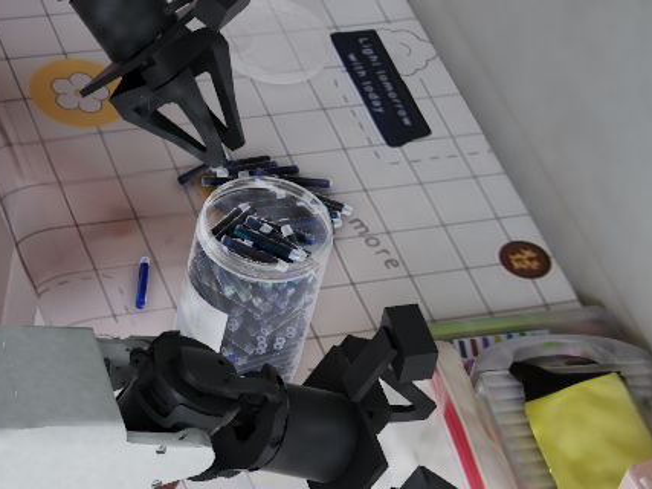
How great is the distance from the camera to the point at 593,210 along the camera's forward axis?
2.159m

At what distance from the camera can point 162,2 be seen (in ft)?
6.352

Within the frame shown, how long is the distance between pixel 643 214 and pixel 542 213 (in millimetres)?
163

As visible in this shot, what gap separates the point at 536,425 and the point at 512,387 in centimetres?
4.6

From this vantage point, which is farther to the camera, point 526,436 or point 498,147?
point 498,147

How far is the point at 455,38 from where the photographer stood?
2344 millimetres

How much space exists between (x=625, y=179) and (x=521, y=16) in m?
0.194

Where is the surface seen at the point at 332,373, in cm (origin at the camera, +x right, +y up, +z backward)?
(0.4, -8.2, -176.4)

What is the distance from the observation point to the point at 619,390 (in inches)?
79.83

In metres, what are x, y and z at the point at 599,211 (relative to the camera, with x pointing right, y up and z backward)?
(0.212, 0.025, -2.151)

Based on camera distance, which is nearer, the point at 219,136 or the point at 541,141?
the point at 219,136

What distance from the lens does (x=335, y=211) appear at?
2204 millimetres

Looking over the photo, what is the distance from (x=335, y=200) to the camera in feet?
7.259

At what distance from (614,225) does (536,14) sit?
19.1 cm

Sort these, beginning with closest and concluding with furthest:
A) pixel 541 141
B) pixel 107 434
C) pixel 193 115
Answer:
1. pixel 107 434
2. pixel 193 115
3. pixel 541 141

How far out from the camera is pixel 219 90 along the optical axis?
1.962 meters

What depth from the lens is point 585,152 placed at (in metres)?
2.159
